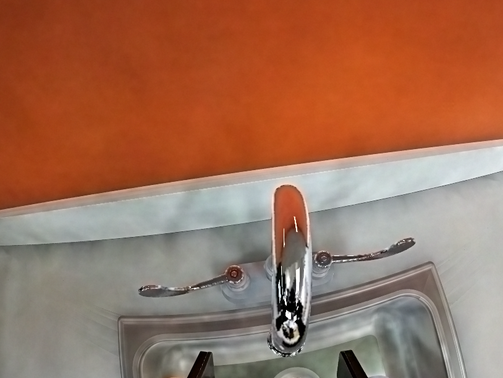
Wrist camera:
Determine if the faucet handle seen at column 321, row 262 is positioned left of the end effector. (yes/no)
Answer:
no
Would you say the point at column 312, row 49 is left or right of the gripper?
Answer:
right
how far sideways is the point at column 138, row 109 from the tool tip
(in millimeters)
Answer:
left 122 mm
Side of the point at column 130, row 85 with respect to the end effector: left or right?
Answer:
left
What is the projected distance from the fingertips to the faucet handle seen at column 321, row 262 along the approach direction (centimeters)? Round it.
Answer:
15 cm
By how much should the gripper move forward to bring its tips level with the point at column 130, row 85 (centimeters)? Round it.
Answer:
4 cm
